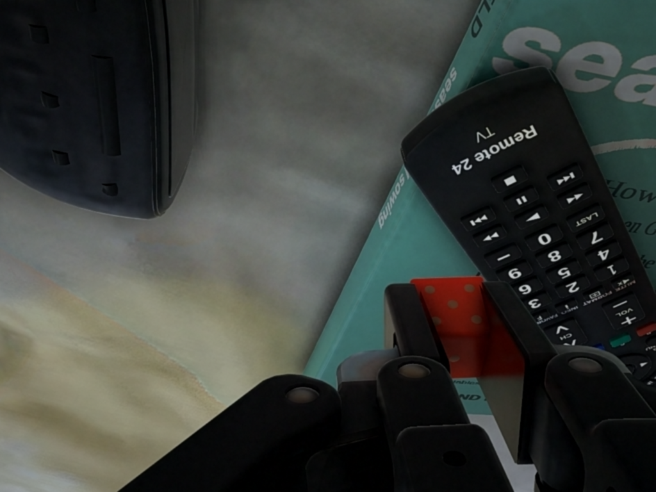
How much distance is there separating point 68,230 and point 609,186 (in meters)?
0.193

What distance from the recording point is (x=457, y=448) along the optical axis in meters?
0.098

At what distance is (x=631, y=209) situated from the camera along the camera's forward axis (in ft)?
0.920

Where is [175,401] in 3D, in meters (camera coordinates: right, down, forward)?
(-0.074, 0.075, 0.377)

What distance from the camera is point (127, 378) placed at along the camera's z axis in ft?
1.180

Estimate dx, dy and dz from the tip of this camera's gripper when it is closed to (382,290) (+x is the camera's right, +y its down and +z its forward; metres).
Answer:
(-0.005, -0.001, 0.124)

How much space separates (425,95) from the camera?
0.265m

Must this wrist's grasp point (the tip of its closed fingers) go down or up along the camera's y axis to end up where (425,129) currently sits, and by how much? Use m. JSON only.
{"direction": "up", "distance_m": 0.051}

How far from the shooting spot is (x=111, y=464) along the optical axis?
16.21 inches

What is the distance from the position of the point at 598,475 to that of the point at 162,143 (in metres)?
0.149

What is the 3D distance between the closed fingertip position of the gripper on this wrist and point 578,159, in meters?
0.090

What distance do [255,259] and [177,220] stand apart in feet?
0.120

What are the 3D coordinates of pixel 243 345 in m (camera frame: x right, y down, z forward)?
(-0.037, 0.044, 0.342)

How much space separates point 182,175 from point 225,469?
165 mm

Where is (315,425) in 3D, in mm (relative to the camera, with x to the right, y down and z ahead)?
(-2, 26, 113)

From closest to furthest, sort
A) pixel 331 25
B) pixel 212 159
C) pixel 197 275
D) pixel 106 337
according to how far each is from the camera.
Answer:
1. pixel 331 25
2. pixel 212 159
3. pixel 197 275
4. pixel 106 337

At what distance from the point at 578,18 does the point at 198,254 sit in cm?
16.0

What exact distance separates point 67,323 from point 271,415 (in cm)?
23.7

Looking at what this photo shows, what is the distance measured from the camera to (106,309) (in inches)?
12.63

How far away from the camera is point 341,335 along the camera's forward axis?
1.031 ft

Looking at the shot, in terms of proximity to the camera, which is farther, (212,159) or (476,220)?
(212,159)

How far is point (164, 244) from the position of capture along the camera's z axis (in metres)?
0.296

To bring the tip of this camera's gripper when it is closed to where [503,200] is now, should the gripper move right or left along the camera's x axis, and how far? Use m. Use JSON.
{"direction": "right", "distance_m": 0.028}

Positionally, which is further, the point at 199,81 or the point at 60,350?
the point at 60,350

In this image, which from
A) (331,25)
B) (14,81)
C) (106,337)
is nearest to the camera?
(14,81)

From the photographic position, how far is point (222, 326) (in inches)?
13.09

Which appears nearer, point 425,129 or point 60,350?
point 425,129
